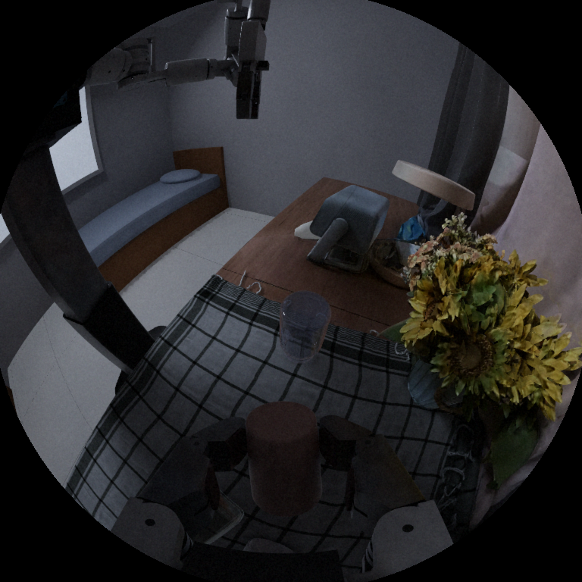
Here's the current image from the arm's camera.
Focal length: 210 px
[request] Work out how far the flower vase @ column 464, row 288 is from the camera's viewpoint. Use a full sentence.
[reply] The z-distance from the camera to the flower vase @ column 464, row 288 is 5.6 inches.
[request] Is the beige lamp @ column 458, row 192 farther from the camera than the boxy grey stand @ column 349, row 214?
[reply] no
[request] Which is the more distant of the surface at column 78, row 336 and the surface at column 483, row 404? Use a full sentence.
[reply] Of the surface at column 78, row 336 and the surface at column 483, row 404, the one farther from the camera is the surface at column 78, row 336.
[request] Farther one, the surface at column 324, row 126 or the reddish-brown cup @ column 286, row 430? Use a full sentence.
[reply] Seen from the camera, of the surface at column 324, row 126 and the reddish-brown cup @ column 286, row 430 the further one is the surface at column 324, row 126.
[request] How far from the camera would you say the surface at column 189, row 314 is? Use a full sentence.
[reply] Seen from the camera, the surface at column 189, row 314 lies at a depth of 15.8 inches.
